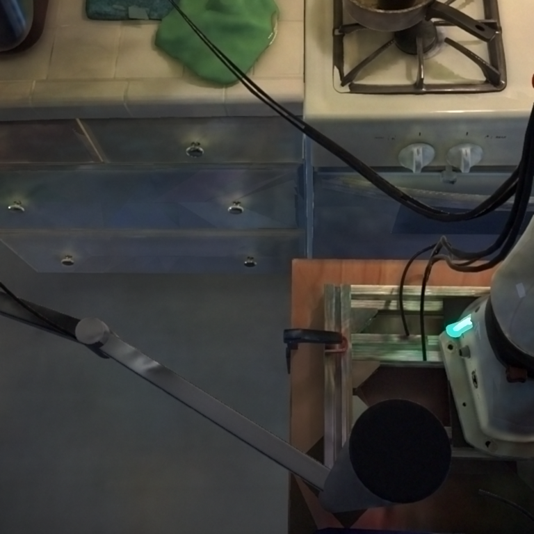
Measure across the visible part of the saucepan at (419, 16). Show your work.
Real span ~ 20.5 cm
Endpoints: (345, 8), (481, 23)
Apparent span = sqrt((481 - 345)**2 + (23 - 8)**2) = 137 px
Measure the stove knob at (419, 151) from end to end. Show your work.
Real span ~ 5.4 cm
Endpoints: (405, 166), (428, 143)
Apparent span = sqrt((428 - 405)**2 + (166 - 143)**2) = 33 px
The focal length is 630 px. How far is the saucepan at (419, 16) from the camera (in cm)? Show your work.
Depth = focal length * real span / apparent span = 630 * 20.5 / 137 = 94.3 cm
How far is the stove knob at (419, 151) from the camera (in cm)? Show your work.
Depth = focal length * real span / apparent span = 630 * 5.4 / 33 = 103.1 cm
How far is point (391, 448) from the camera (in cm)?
21.6
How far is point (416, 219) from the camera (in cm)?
122.7
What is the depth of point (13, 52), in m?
1.021
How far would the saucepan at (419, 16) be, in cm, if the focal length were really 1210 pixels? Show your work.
Depth = focal length * real span / apparent span = 1210 * 20.5 / 137 = 181.1 cm
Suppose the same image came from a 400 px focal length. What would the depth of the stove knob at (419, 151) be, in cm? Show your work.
Depth = focal length * real span / apparent span = 400 * 5.4 / 33 = 65.5 cm
